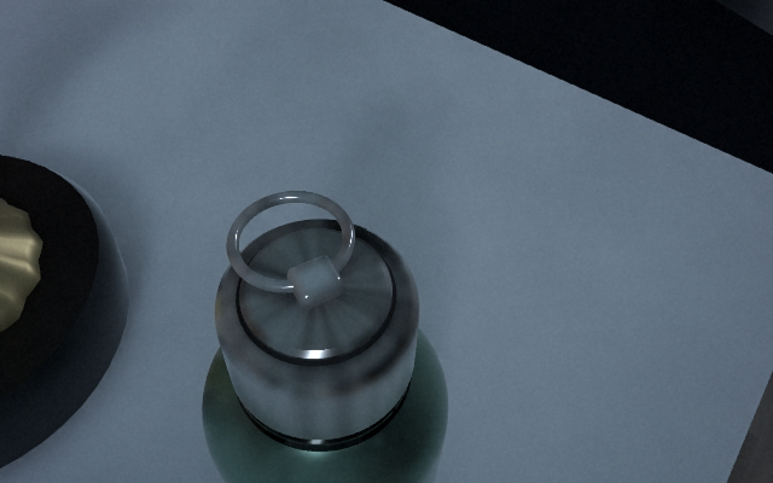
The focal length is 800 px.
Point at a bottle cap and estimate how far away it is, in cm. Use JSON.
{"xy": [346, 351], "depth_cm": 16.1}
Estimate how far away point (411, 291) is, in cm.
17.2
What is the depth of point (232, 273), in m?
0.173
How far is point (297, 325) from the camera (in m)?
0.163
